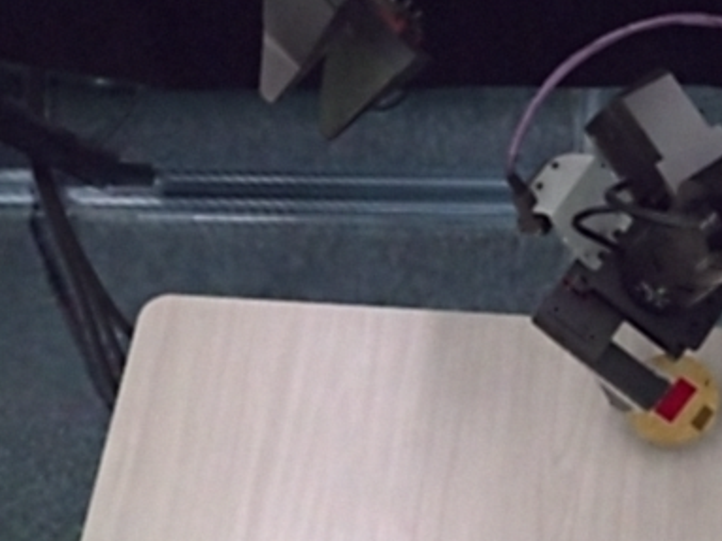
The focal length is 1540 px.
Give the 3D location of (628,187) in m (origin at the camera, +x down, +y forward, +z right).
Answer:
(-0.051, 0.949, 0.165)

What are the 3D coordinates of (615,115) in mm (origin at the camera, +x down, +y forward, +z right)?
(-94, 937, 155)

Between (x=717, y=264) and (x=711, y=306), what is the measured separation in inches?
4.41

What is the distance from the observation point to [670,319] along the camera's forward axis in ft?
3.321

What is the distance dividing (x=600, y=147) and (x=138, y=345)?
1.501 ft

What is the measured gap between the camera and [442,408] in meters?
1.180

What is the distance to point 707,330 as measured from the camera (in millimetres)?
1022

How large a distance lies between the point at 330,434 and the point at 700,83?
3.065ft

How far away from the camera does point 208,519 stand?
1.151m

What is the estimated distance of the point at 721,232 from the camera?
0.852 meters

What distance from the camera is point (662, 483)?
3.684ft

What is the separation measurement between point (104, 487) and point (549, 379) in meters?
0.350

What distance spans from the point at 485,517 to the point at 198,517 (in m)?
0.214

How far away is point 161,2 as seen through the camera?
1.785 meters

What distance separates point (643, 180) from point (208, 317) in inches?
17.43

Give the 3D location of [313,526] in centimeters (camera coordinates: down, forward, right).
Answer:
(19.0, 113.7, -3.5)

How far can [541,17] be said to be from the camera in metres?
1.748

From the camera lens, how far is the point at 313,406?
1195 mm
